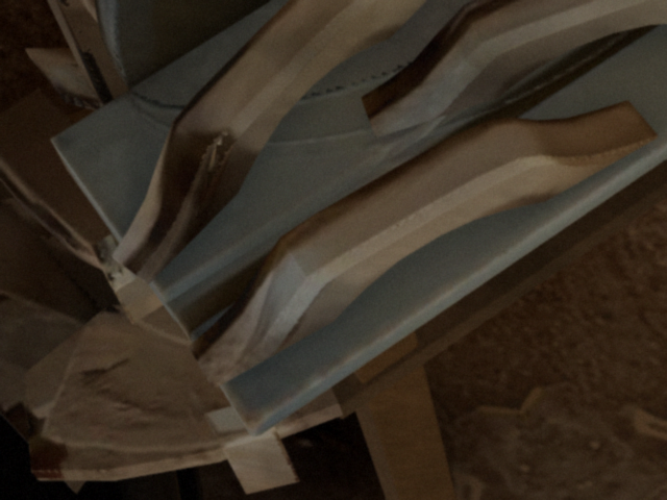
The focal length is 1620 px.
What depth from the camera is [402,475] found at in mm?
1304

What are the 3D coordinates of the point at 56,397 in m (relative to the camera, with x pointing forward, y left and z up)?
(1.139, 0.195, -0.104)

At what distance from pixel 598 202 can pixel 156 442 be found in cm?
56.4

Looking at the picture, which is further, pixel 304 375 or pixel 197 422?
pixel 197 422

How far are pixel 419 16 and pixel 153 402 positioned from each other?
537 millimetres

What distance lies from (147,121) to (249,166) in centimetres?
5.5

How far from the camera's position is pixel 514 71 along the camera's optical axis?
599 mm

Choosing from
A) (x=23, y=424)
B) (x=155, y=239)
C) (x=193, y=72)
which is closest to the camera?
(x=155, y=239)

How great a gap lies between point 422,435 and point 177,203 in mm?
713

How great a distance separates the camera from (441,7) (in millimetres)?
638

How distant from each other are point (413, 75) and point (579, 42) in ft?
0.207

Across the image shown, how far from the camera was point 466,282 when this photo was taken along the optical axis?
1.893 ft

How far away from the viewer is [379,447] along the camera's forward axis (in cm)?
126.0

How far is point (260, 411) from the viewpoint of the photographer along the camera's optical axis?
0.561 m

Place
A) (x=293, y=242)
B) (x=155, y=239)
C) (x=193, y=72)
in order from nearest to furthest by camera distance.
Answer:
(x=293, y=242)
(x=155, y=239)
(x=193, y=72)

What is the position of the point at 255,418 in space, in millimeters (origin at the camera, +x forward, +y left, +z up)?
(560, 27, -58)

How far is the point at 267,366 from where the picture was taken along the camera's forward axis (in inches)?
22.42

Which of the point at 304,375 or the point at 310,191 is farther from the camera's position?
the point at 310,191

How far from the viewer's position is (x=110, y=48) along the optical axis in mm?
631

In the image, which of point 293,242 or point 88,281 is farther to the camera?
point 88,281

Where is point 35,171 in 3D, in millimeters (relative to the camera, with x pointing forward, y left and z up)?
(1153, 212, 56)

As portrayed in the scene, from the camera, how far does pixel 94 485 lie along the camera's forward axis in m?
1.293

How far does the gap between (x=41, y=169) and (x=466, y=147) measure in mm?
648
